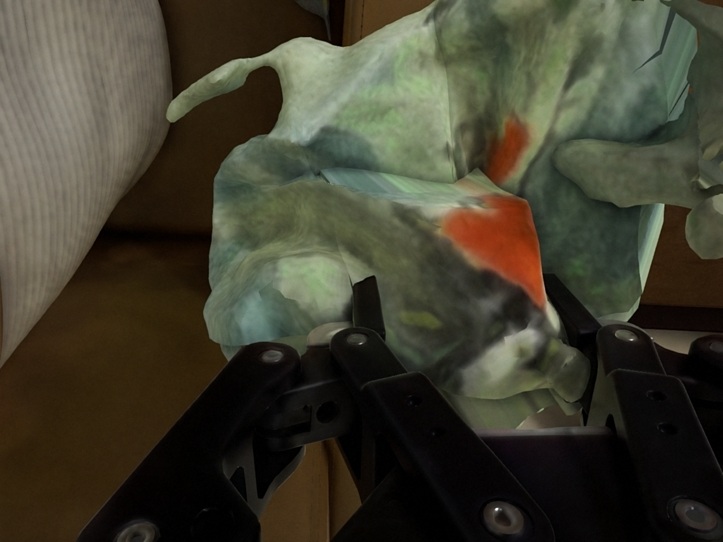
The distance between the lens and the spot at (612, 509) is 3.2 in.
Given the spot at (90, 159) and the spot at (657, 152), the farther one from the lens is the spot at (90, 159).
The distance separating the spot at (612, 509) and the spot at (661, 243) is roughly 48.7 in.
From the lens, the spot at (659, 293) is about 47.4 in away.
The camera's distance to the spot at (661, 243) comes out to 45.6 in.
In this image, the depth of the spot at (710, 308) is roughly 48.1 in.
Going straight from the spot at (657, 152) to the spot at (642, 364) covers 2.3 in.
